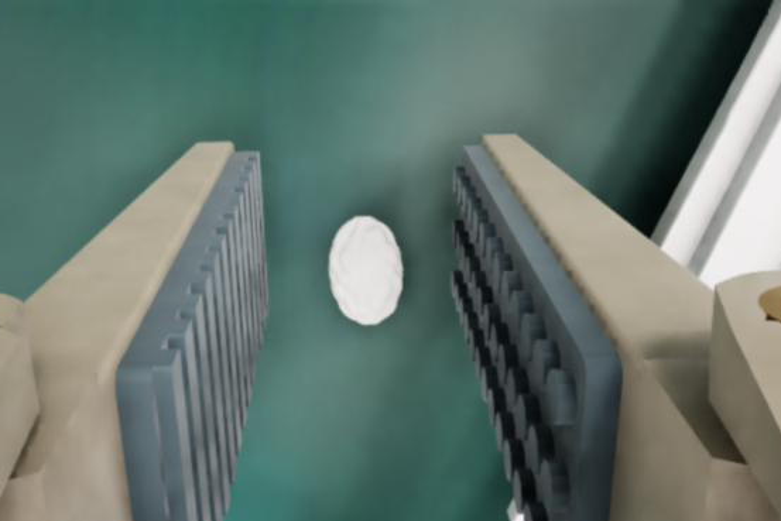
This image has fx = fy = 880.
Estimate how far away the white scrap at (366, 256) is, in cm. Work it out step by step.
Physical size: about 1.4 cm
Opposite edges: (366, 216), (366, 324)
Apparent size = 324 - 216 = 108 px
Depth = focal length * physical size / apparent size = 880 * 1.4 / 108 = 11.4 cm
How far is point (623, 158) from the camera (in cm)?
11.0
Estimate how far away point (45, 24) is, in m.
0.105
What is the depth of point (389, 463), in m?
0.122
